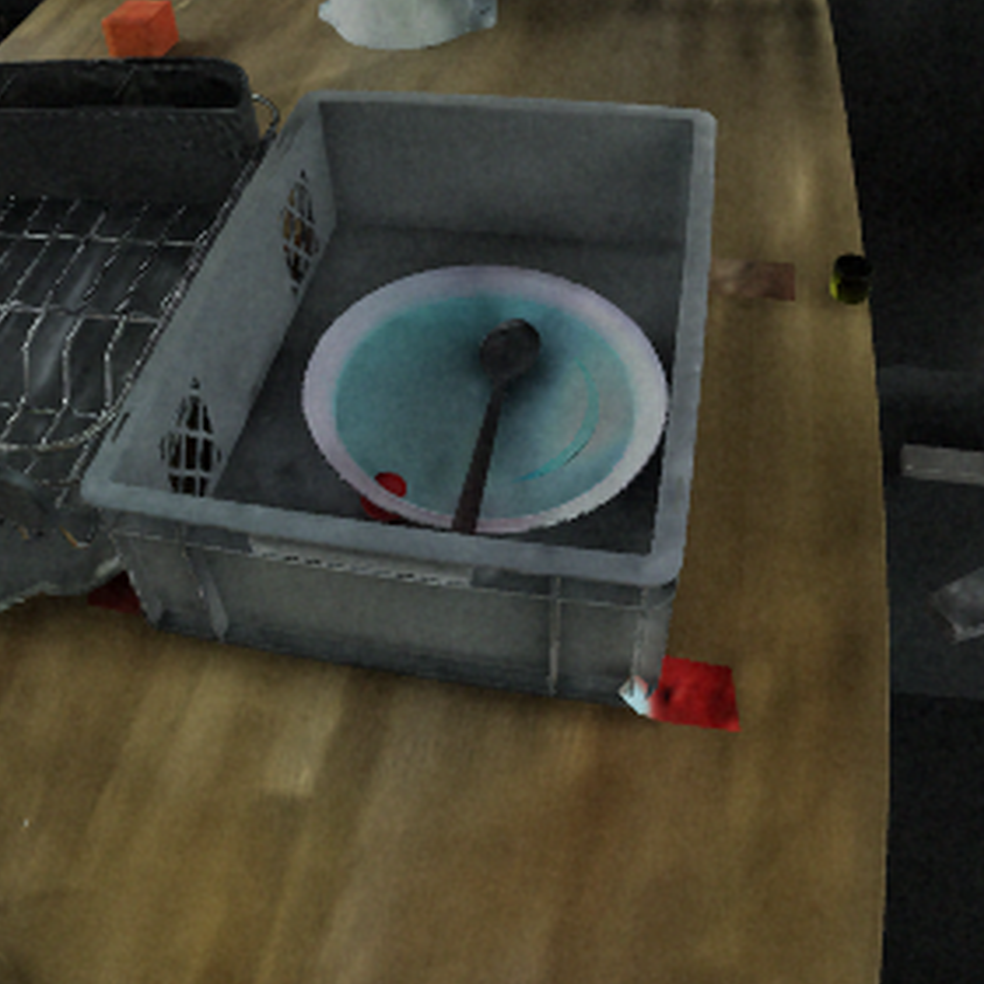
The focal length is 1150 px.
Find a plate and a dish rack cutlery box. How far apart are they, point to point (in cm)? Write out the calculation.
Plate: at (397, 358), depth ~ 75.0 cm
Dish rack cutlery box: at (159, 145), depth ~ 79.2 cm
Gap across the image ~ 22.6 cm
Depth gap = 79.2 - 75.0 = 4.2 cm
Distance = sqrt(gap across the image**2 + depth gap**2) = sqrt(22.6**2 + 4.2**2) = 23.0 cm
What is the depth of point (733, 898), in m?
0.486
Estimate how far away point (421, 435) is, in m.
0.700
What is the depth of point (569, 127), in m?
0.774
